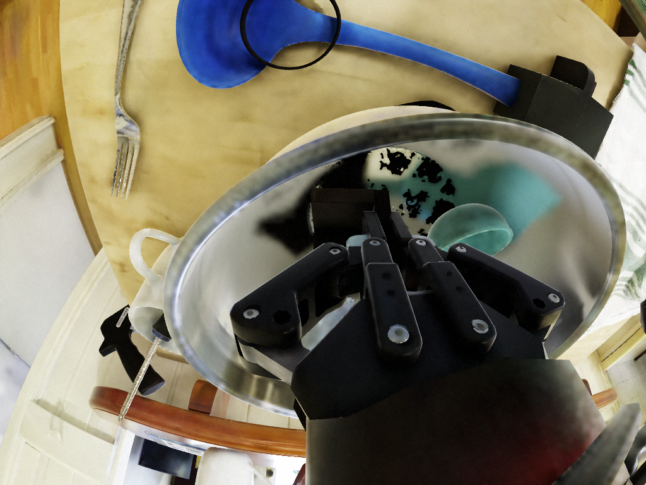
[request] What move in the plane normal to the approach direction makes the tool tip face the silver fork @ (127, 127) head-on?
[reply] 0.200 metres to the left, 0.065 metres up
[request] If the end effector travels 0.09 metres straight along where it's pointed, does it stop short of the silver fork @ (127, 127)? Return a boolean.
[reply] False
